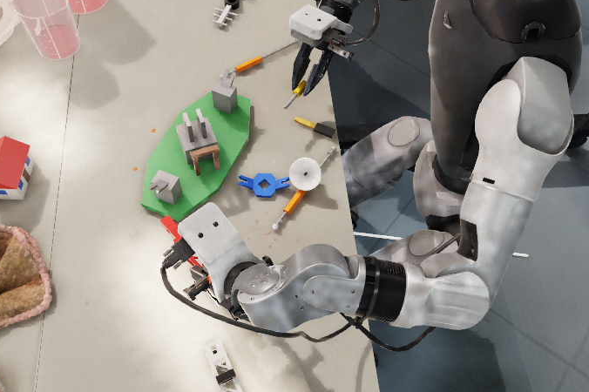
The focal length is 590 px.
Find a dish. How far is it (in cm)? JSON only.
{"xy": [308, 167], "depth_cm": 82.8}
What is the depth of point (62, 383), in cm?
68.8
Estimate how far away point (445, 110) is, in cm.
71.1
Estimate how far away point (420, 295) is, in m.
0.562
